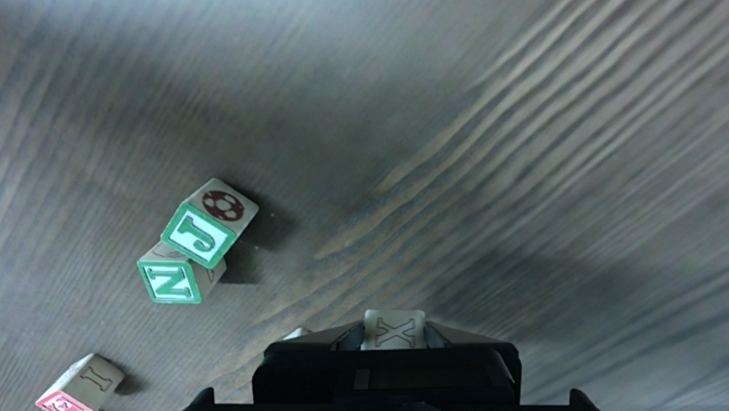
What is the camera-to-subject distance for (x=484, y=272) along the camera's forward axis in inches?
8.49

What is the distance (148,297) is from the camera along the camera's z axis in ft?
0.85

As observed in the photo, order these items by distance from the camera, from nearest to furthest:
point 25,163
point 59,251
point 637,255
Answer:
point 637,255 → point 25,163 → point 59,251

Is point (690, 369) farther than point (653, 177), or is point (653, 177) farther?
point (690, 369)

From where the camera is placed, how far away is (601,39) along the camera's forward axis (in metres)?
0.15

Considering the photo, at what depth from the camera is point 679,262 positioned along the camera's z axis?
0.20m

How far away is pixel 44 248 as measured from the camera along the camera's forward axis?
247mm

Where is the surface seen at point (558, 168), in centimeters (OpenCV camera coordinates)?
(10.6, -2.1, 17.8)

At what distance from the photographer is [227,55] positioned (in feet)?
0.57

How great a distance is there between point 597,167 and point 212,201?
0.669 ft

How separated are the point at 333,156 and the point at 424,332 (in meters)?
0.10

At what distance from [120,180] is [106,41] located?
0.247 feet

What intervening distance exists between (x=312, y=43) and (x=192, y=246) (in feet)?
0.40

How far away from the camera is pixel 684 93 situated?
15.3cm

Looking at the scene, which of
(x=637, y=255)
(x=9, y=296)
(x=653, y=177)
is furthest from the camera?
(x=9, y=296)

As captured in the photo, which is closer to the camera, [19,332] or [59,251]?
[59,251]

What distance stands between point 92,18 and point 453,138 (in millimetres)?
179

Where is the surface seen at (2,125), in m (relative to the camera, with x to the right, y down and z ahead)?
(-0.190, -0.044, 0.208)

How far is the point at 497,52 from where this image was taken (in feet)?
0.51

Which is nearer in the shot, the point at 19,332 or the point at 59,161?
the point at 59,161

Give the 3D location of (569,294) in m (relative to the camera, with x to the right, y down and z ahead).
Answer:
(0.135, 0.057, 0.216)

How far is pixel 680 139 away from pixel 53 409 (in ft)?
1.42

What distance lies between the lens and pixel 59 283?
0.26 m
